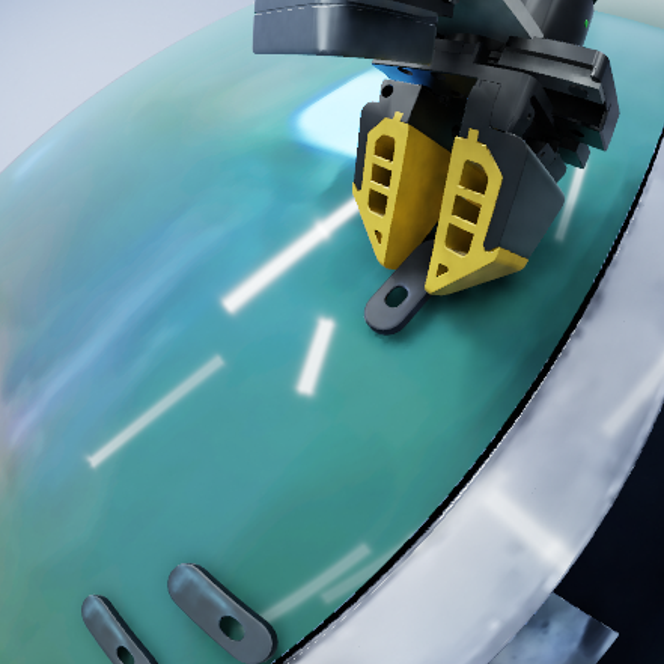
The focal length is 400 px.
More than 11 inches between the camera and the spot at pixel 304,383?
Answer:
No.
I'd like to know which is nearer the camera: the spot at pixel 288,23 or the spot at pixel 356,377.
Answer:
The spot at pixel 288,23.
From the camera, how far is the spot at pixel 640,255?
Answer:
~5.7 inches.
